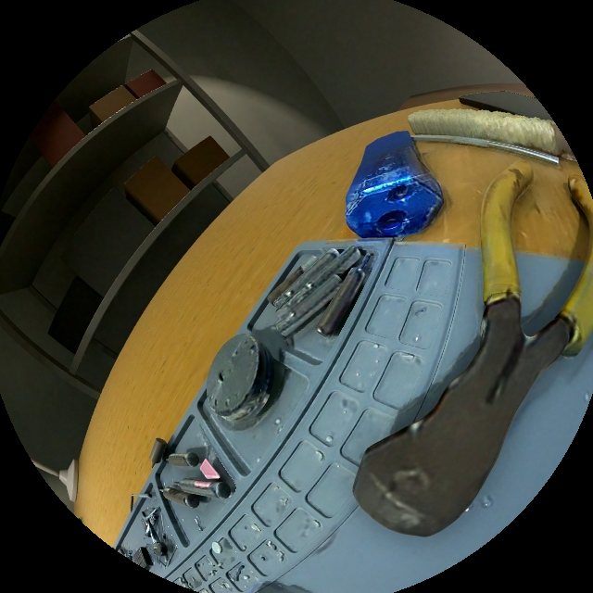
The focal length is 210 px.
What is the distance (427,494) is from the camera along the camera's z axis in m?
0.017

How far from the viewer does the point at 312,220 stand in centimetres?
11.7

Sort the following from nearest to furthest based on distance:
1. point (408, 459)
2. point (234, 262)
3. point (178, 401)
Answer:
1. point (408, 459)
2. point (178, 401)
3. point (234, 262)

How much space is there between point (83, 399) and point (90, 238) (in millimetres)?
839

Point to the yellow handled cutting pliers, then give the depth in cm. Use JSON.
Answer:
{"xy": [440, 462], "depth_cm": 1.9}

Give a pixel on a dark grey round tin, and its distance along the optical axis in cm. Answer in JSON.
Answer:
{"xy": [241, 378], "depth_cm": 5.8}

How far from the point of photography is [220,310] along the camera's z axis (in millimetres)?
116

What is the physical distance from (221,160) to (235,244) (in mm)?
746

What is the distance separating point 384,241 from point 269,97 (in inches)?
67.72

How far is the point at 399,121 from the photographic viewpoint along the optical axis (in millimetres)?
165

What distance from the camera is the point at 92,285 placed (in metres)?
0.447

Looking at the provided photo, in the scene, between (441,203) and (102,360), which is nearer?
(441,203)

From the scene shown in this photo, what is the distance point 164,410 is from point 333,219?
0.453ft

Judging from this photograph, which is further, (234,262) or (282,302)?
(234,262)

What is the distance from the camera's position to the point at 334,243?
0.271 feet

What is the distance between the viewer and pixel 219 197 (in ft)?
3.311

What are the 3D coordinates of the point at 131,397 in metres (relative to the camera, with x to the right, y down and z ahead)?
(-0.144, 0.087, 0.133)

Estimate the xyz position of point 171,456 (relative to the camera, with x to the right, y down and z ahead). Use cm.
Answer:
(-4.7, 6.0, 5.5)

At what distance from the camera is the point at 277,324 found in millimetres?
67
